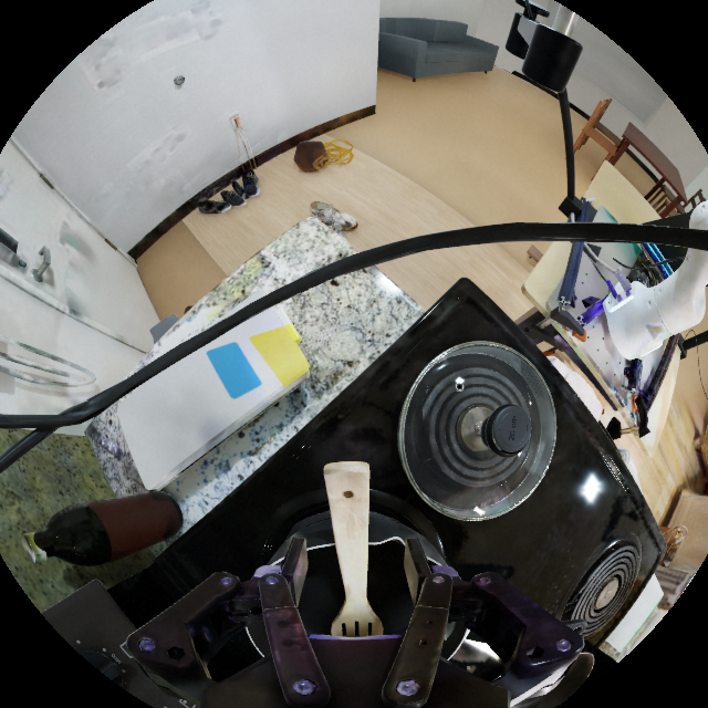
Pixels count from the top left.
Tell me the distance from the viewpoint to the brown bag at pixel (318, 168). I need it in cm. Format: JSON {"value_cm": 158.5}
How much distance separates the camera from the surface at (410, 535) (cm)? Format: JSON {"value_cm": 22.2}
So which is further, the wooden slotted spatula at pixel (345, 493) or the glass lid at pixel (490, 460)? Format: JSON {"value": "glass lid"}
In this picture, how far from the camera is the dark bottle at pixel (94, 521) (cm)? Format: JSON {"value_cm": 16.9}
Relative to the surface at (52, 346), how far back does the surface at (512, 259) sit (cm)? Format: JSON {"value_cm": 103.3}
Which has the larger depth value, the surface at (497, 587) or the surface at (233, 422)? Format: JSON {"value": "surface at (233, 422)"}
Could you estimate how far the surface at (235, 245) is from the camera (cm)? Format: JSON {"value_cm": 146.1}
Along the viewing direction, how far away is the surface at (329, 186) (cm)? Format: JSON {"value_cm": 157.8}
